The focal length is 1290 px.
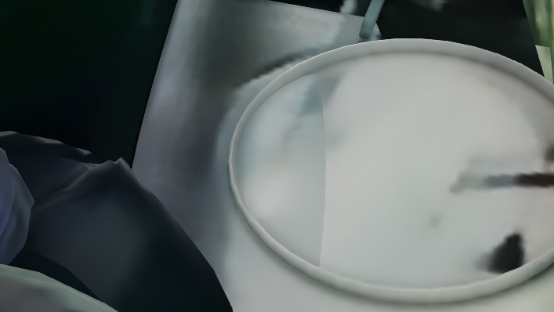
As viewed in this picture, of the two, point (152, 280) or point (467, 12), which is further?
point (467, 12)

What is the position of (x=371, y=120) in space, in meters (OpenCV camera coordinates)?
(0.064, -0.024, 0.873)

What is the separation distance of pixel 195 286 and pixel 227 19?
301 mm

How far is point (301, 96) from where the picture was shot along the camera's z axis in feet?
2.928

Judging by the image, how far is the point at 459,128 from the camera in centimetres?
86.3

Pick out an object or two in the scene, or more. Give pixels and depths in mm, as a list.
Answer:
- white round plate (422,114): 875 mm

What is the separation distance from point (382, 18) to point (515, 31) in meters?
0.098

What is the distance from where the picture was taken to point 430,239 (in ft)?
2.598

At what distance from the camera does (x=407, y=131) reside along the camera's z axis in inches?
34.01

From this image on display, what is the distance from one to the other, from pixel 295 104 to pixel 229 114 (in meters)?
0.047

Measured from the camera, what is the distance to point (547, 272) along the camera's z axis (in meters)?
0.772

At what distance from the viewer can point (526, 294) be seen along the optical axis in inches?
29.92

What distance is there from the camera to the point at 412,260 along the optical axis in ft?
2.559

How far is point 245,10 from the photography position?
959mm

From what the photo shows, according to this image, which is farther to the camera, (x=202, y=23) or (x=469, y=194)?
(x=202, y=23)

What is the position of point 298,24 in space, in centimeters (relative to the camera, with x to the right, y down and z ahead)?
(1.6, -9.7, 95.2)

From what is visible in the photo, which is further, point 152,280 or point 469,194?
point 469,194

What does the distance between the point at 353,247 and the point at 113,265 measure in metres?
0.171
